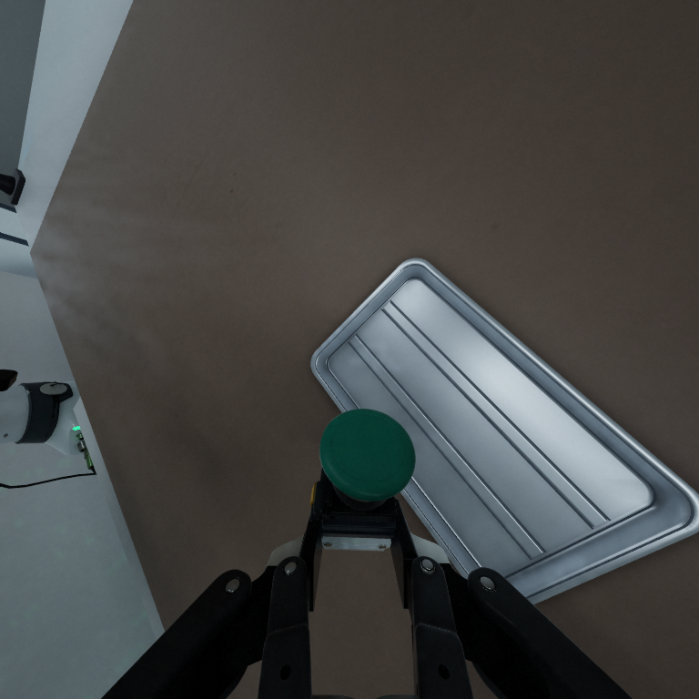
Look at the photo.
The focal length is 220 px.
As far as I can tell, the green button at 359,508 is 9.1 cm from the camera.
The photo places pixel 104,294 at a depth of 40.4 cm.
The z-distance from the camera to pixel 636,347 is 13.9 cm.
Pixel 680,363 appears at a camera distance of 13.1 cm.
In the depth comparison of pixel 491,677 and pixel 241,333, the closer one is pixel 491,677.
